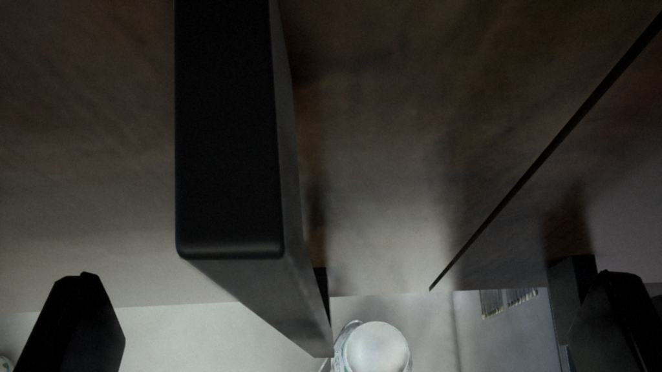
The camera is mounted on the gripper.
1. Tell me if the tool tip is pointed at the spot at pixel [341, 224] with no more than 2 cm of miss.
no
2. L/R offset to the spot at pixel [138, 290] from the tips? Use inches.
For the spot at pixel [138, 290]: 3.6 in to the left.
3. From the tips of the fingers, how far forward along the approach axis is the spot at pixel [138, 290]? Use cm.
Looks like 8.9 cm.
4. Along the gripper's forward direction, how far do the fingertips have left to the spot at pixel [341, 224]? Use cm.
Something like 4.4 cm.
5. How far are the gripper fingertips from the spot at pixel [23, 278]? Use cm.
I'd put it at 17.0 cm.
